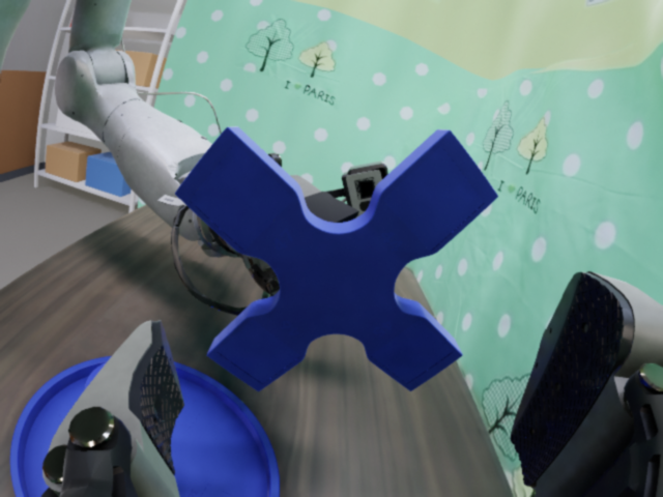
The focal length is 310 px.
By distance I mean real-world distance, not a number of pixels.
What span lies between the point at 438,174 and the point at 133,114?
0.38 meters

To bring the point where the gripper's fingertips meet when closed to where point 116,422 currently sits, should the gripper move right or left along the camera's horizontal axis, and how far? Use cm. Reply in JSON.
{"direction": "left", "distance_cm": 4.1}

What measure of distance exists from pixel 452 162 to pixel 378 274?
0.151 feet

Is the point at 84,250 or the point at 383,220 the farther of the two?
the point at 84,250

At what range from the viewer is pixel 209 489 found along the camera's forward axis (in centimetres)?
16.1

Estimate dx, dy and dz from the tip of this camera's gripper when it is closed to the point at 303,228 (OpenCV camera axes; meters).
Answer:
(-0.019, -0.029, 0.012)

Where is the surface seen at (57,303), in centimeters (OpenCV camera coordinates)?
(-30.4, 6.2, 25.1)

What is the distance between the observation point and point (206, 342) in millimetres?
306

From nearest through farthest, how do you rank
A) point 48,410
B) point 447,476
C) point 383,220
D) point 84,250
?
1. point 383,220
2. point 48,410
3. point 447,476
4. point 84,250

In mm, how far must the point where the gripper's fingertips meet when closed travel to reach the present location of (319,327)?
32

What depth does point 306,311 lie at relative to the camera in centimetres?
11.4

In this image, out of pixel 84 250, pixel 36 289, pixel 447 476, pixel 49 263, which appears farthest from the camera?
pixel 84 250

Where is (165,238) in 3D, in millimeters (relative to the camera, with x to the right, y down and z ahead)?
(-276, -16, 471)

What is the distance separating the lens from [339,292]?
0.365 ft

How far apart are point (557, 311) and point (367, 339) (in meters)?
0.07

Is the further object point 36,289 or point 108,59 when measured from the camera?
point 108,59

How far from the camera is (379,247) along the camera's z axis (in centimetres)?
10.5

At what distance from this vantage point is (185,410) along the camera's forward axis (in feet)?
0.71

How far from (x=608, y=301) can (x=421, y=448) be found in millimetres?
284

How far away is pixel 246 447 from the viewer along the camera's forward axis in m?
0.20

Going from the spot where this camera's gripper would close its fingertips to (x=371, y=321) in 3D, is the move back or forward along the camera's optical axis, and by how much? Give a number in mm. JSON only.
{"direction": "forward", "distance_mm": 26}

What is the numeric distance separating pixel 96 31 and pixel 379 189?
48.0cm

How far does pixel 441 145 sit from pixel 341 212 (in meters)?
0.05

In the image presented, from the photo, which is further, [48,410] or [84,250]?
[84,250]

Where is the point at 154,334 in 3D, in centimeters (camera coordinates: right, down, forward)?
(-4.3, 2.1, 6.5)

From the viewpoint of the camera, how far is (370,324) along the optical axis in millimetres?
117

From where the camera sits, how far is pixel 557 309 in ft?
0.23
